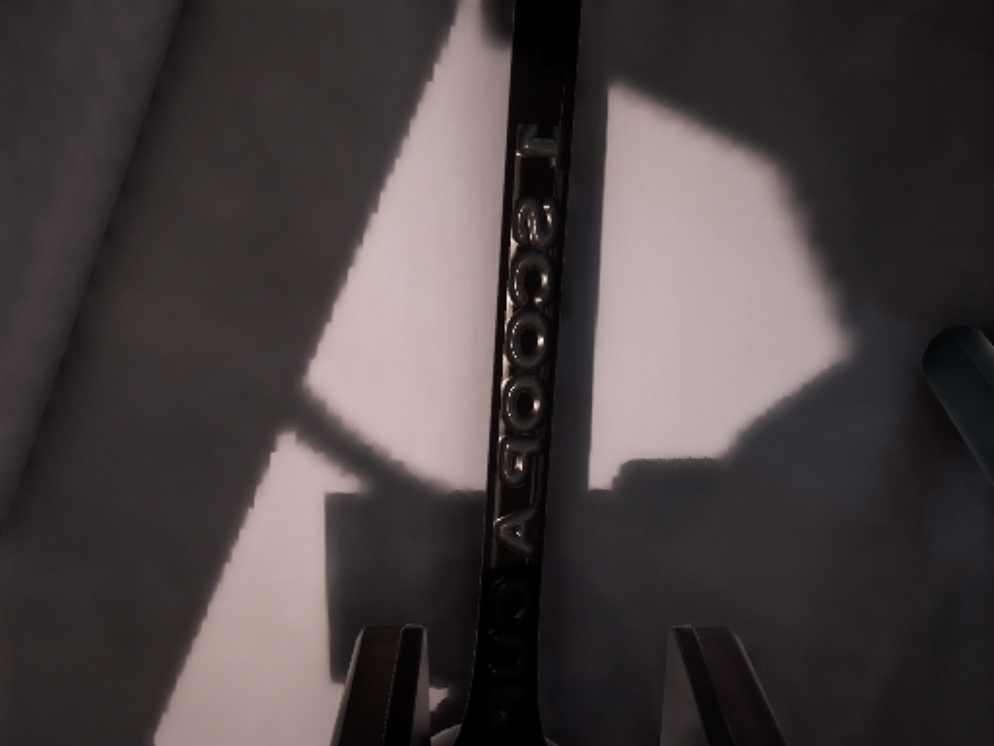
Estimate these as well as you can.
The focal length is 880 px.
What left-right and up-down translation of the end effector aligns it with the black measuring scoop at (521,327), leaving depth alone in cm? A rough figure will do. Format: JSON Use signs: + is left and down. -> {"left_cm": 0, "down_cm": -4}
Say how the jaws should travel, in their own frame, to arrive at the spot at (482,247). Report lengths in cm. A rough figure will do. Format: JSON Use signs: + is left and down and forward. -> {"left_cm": 1, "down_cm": -5, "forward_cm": 2}
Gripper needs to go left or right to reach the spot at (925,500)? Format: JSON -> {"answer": "right"}
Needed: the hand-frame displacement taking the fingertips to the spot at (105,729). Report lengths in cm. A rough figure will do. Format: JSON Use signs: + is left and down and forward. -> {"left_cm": 6, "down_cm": 2, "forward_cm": 2}
